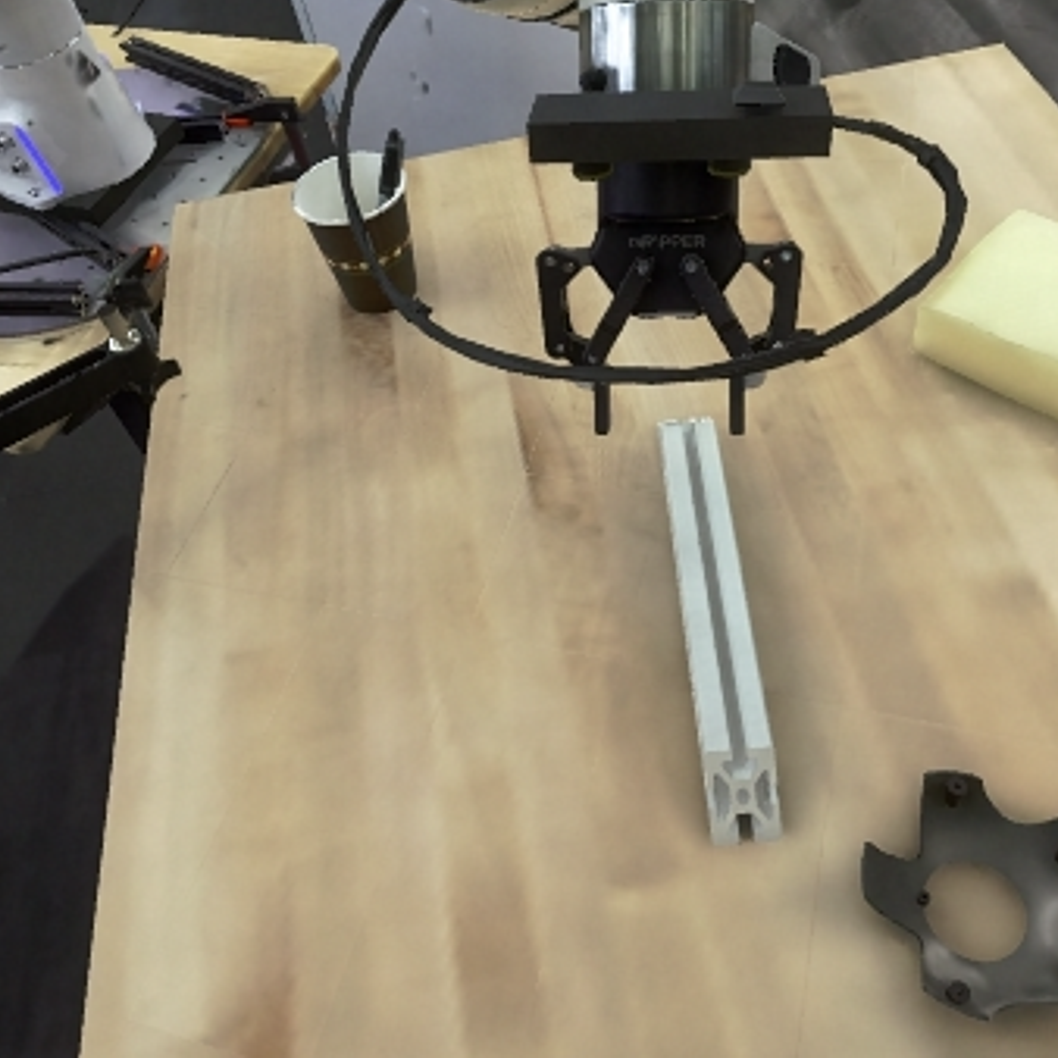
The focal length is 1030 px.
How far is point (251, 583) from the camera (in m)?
0.696
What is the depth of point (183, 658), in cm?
66.5
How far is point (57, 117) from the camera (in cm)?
104.2
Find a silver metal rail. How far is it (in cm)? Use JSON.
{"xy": [712, 649], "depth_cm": 58.8}
